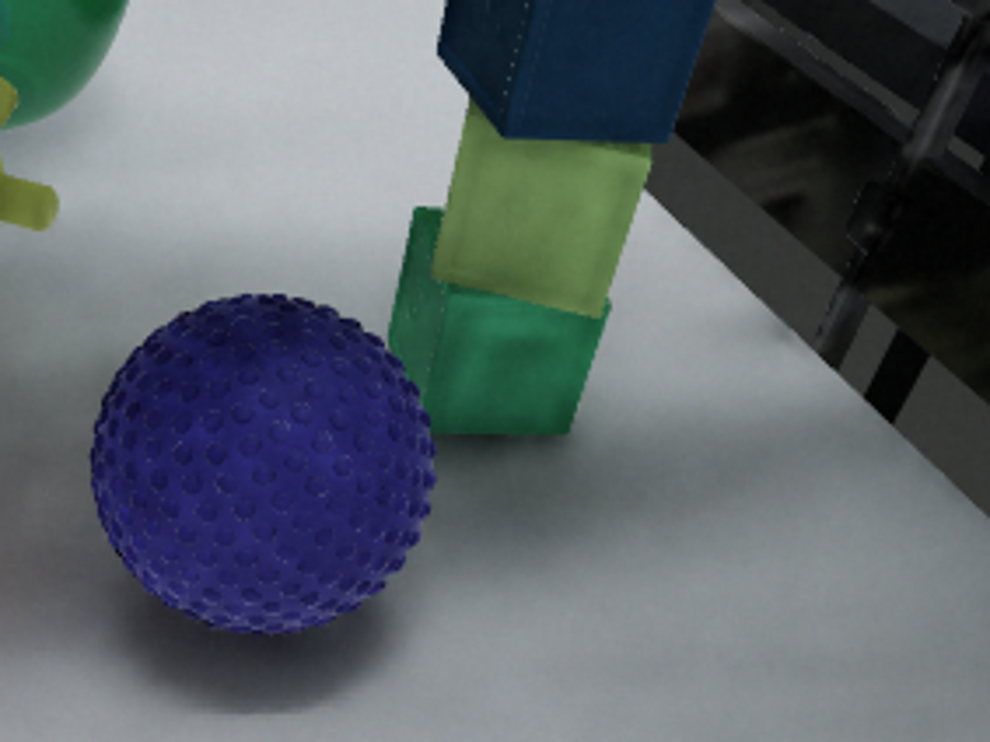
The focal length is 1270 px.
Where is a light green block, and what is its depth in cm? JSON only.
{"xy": [508, 204], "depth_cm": 36.9}
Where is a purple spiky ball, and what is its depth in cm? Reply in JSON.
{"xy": [236, 435], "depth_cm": 27.9}
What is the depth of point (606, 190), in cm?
36.4
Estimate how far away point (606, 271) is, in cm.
37.9
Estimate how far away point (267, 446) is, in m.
0.280
